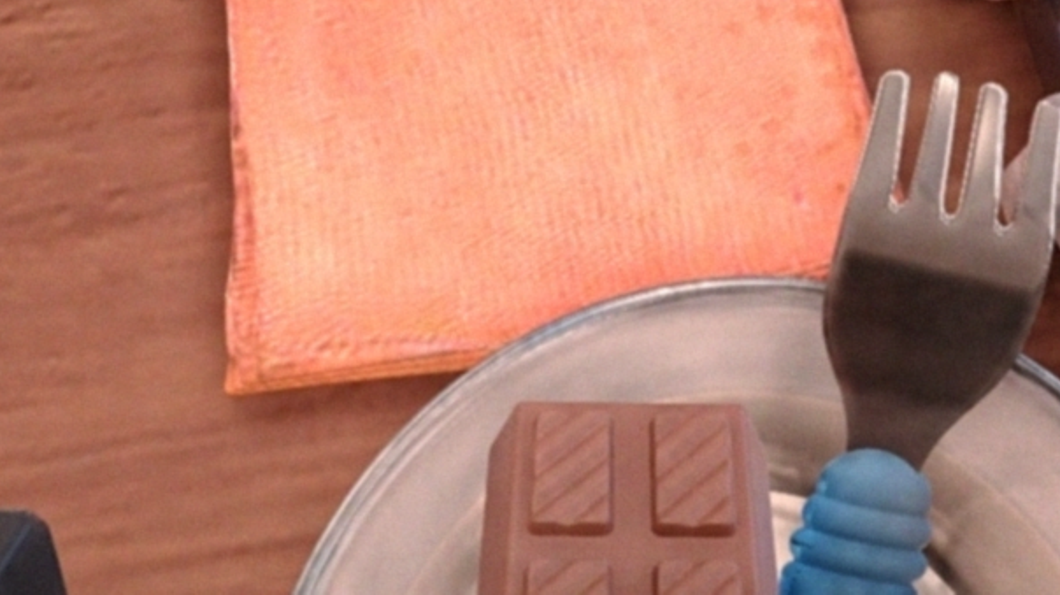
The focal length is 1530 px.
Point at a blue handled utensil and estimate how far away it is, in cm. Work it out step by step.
Location: (948, 320)
Endpoints: (821, 322), (1008, 369)
Span in the image = sqrt((1008 - 821)^2 + (369 - 322)^2) = 193 px
Real span: about 2.4 cm
Distance = focal length * real span / span in the image = 1530 * 2.4 / 193 = 19.0 cm
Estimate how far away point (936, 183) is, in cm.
19.5
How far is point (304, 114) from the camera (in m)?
0.250
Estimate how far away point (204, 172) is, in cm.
25.5
